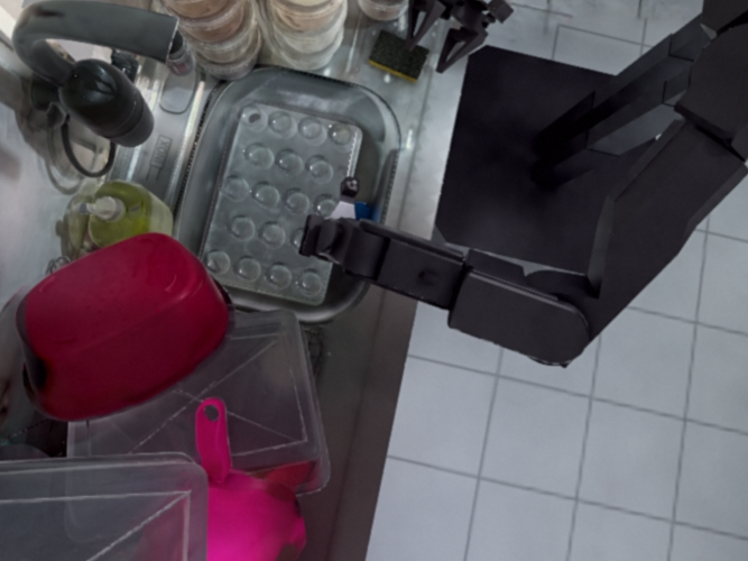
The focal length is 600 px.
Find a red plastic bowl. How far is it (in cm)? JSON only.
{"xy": [75, 368], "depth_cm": 63.8}
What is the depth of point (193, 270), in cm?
69.3
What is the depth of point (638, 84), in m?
1.210
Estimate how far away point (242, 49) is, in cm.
93.8
